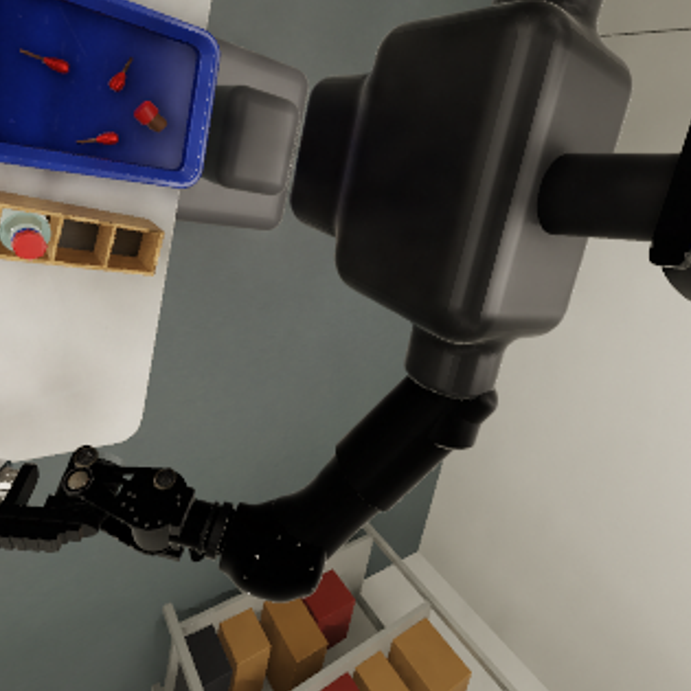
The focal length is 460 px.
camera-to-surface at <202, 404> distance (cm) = 177.4
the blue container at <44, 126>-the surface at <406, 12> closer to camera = blue container at <44, 126>
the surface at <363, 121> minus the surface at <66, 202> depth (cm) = -14.7
